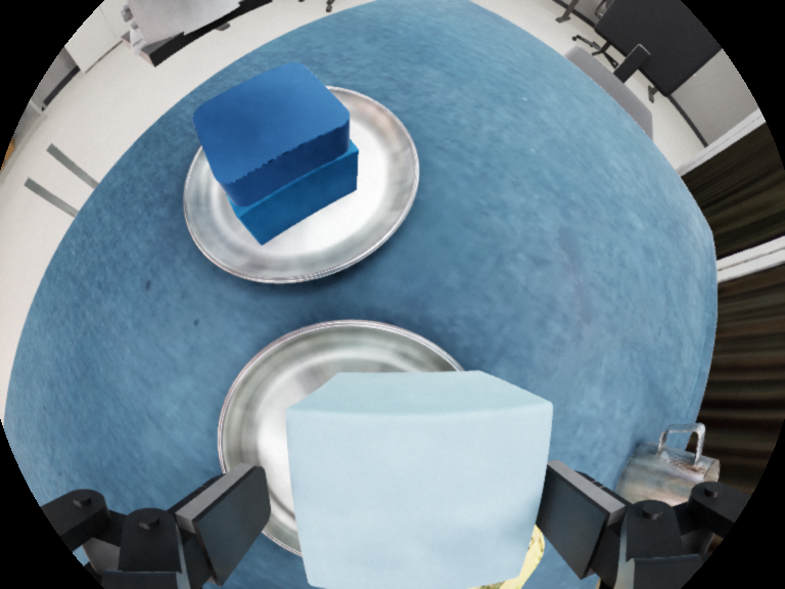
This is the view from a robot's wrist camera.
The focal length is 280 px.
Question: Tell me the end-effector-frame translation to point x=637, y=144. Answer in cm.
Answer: 30.4 cm right, 27.0 cm up, 11.2 cm forward.

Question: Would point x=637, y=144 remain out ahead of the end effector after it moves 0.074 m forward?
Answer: Yes.

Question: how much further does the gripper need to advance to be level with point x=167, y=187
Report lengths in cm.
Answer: 4.4 cm.

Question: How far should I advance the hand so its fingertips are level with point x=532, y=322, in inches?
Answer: 2.8 in.

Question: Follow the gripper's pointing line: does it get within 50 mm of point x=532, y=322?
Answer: No.

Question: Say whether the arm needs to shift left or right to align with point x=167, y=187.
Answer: Left.

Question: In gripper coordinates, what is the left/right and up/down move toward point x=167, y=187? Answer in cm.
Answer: 15.5 cm left, 14.4 cm up.

